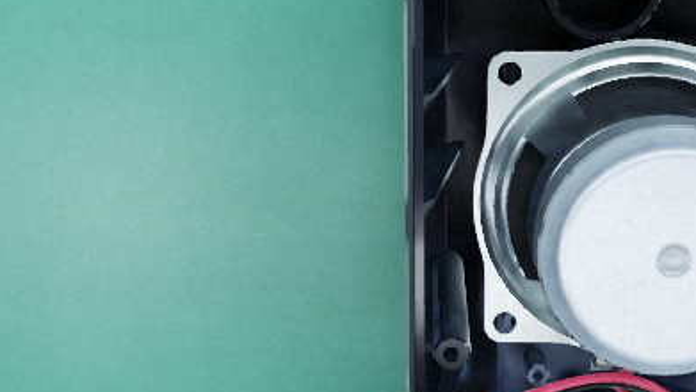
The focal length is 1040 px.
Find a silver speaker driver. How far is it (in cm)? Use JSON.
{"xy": [675, 234], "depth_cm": 17.9}
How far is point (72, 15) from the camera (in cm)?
22.9
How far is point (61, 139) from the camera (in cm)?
23.4
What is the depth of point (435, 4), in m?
0.205
